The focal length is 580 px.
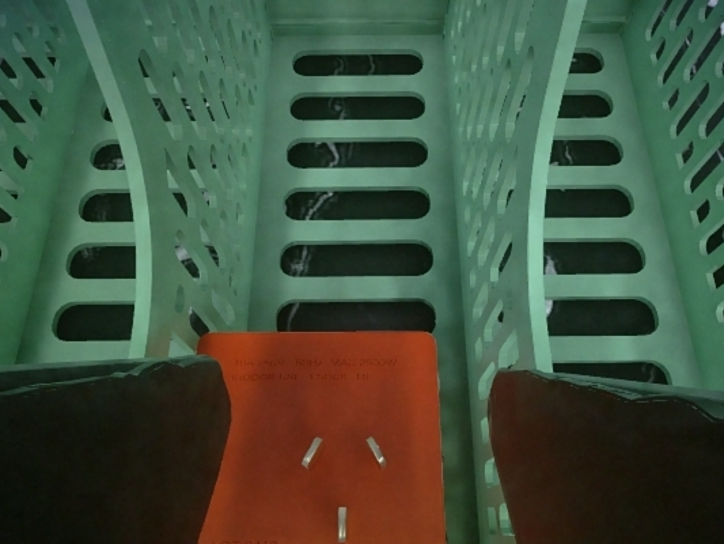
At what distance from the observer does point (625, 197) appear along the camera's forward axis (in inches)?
9.09

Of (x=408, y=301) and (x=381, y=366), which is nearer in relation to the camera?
(x=381, y=366)

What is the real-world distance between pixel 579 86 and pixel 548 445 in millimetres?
223

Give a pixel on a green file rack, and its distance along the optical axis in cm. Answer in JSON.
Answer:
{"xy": [30, 284], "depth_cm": 21.3}

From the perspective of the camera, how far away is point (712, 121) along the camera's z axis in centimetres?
24.5

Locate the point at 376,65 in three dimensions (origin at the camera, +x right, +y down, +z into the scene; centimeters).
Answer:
(0.7, -9.3, 26.0)

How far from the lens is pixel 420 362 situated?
0.465ft

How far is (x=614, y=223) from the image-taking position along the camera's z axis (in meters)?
0.221

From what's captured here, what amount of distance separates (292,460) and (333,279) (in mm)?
90

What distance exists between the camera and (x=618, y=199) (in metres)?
0.231

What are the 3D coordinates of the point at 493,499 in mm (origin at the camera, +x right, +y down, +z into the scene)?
(36, 62, 156)

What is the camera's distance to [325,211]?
0.231 meters

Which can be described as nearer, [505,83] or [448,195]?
[505,83]

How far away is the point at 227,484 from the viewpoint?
131 mm

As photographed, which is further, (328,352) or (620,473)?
(328,352)

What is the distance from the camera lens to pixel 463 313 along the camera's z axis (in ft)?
0.678

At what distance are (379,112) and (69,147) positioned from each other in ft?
0.423
